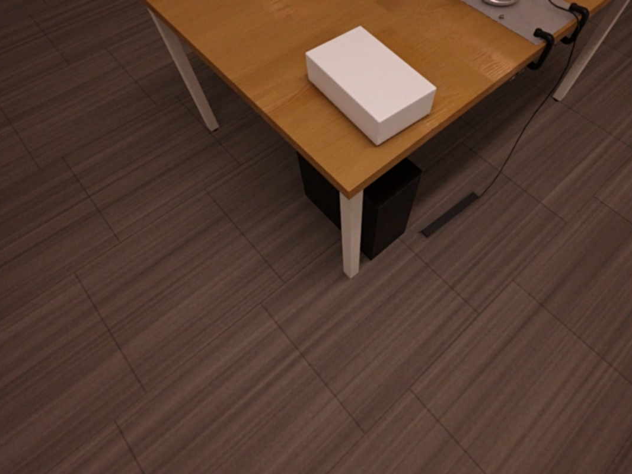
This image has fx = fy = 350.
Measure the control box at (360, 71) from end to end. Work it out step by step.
Actual size: about 27.3 cm
Edges: (329, 41), (413, 123)
Apparent size = sqrt((413 - 329)^2 + (123 - 41)^2) = 117 px
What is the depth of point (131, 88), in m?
1.879
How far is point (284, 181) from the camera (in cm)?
162.7
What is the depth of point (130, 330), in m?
1.325
